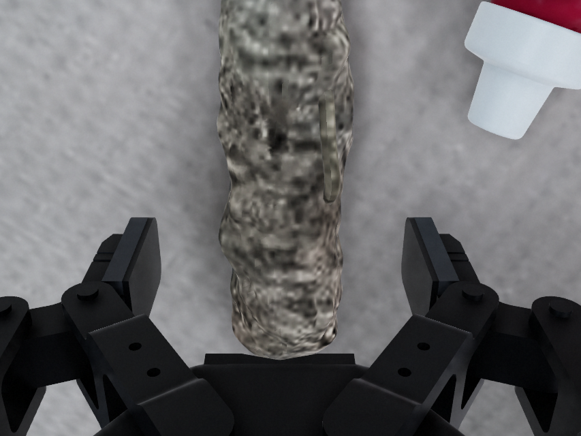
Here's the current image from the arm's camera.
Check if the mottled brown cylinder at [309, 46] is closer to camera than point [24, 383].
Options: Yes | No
No
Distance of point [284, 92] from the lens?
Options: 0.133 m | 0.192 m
0.192 m
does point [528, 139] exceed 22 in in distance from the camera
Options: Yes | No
No
